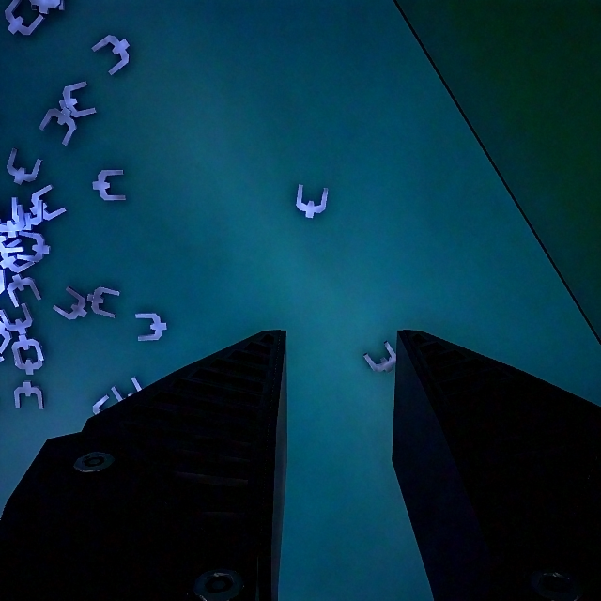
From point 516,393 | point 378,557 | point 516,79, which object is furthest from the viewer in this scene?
point 378,557

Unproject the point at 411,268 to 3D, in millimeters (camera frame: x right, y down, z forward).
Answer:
(26, -7, 156)

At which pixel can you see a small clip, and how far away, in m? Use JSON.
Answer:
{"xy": [387, 363], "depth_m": 0.161}

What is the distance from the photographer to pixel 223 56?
0.471 feet

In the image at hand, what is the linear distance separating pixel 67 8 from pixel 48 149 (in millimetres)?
29

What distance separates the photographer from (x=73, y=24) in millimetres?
142

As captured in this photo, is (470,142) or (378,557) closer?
(470,142)

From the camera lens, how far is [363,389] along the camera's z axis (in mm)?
165

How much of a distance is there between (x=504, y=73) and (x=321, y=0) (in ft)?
0.139

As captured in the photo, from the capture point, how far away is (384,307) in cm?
15.9

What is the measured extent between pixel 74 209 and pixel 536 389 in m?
0.106

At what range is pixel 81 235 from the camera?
0.505 feet

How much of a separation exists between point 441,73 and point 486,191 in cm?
2.7

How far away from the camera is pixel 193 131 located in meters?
0.148

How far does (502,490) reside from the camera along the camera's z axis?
0.253 ft

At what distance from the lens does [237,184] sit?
0.151 m

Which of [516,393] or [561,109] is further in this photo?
[561,109]

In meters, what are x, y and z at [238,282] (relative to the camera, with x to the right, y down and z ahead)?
(-0.014, -0.004, 0.157)
